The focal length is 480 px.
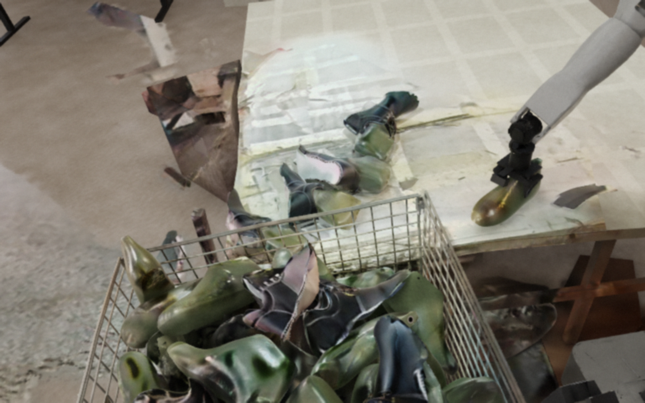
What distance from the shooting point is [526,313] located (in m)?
1.83

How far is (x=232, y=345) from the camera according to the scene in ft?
3.25

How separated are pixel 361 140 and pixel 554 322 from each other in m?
1.04

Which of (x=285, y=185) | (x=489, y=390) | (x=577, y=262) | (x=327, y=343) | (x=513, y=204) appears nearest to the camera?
(x=489, y=390)

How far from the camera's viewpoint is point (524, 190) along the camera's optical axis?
137.5cm

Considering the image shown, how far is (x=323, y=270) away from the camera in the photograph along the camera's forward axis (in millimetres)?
1213

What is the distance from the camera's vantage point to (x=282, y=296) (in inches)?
43.72

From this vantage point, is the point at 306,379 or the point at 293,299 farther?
the point at 293,299

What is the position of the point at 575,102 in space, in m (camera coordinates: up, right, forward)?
(0.246, 0.632, 1.206)

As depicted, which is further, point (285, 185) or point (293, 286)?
point (285, 185)

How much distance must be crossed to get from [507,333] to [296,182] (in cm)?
97.9

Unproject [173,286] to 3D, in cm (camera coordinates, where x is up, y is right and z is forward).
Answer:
(-22.0, -38.5, 125.0)

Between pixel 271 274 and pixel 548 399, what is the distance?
0.71m

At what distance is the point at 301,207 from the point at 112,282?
555 mm

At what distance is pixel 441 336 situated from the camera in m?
1.20

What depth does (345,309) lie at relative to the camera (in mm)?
1104

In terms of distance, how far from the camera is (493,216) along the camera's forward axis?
54.27 inches
